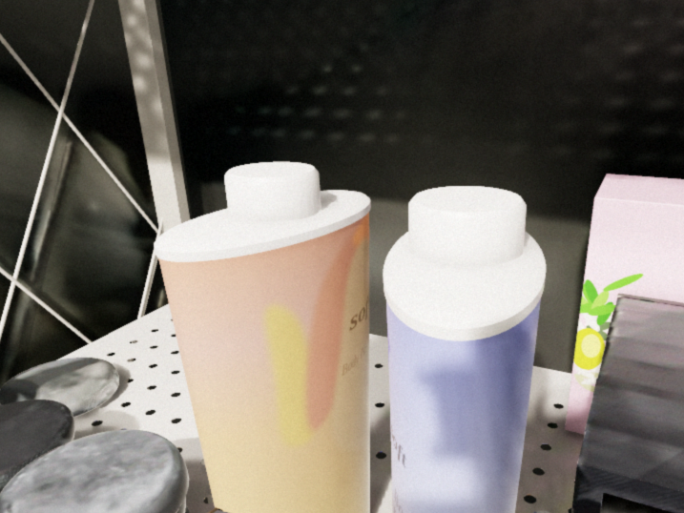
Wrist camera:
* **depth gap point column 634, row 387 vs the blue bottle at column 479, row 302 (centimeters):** 9.3
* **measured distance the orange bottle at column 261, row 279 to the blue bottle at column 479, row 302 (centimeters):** 9.5
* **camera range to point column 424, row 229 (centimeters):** 17.2
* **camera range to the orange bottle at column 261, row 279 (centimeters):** 21.3
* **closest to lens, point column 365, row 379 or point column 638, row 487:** point column 638, row 487
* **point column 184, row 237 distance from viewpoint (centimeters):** 20.7
